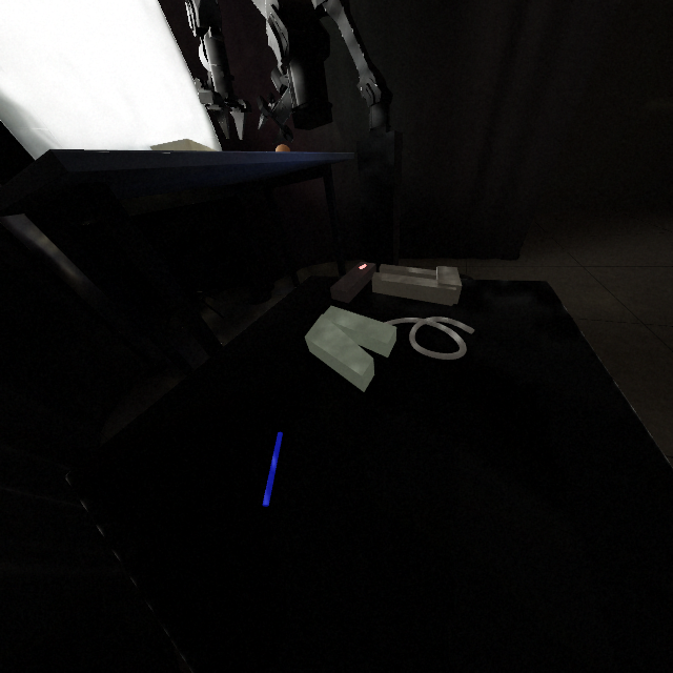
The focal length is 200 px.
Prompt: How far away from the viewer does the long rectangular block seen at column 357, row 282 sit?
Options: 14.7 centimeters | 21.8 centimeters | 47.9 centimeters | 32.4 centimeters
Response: 47.9 centimeters

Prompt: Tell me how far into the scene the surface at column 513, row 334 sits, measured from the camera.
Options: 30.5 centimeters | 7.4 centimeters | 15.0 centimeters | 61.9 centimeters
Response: 30.5 centimeters

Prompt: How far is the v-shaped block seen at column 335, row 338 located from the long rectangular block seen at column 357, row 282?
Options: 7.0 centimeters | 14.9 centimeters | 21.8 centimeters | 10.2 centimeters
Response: 21.8 centimeters

